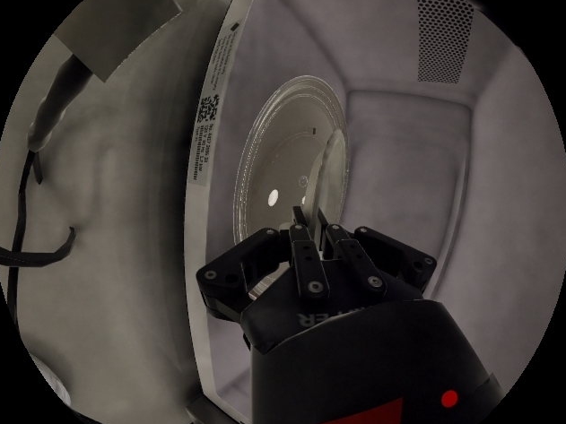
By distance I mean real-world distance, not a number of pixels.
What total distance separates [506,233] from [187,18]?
326 mm

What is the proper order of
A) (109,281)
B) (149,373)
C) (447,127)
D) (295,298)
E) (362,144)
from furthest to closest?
(362,144)
(447,127)
(149,373)
(109,281)
(295,298)

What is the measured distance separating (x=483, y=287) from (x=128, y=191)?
1.016 feet

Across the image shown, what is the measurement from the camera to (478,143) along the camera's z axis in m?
0.167

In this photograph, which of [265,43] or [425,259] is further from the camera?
[265,43]

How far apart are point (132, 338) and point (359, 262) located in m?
0.202

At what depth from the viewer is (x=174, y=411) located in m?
0.163

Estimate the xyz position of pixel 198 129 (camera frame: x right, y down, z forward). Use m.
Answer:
(-0.057, -0.056, 0.119)

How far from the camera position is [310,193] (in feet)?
0.489

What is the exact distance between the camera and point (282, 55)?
0.449ft

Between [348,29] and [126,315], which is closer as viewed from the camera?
[126,315]

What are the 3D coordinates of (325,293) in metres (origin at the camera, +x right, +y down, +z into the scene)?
(0.016, 0.030, 0.069)

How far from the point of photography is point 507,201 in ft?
0.319

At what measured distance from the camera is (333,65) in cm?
22.2

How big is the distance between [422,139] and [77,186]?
400 mm

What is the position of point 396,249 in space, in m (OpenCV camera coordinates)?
(0.067, 0.022, 0.103)

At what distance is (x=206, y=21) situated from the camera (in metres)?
0.112

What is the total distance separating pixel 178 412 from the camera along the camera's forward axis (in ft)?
0.553

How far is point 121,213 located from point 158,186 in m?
0.036

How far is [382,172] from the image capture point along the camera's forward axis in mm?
293

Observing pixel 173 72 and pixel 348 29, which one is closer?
pixel 173 72

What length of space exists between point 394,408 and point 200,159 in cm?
14.1

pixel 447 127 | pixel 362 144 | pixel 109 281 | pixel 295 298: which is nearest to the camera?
pixel 295 298
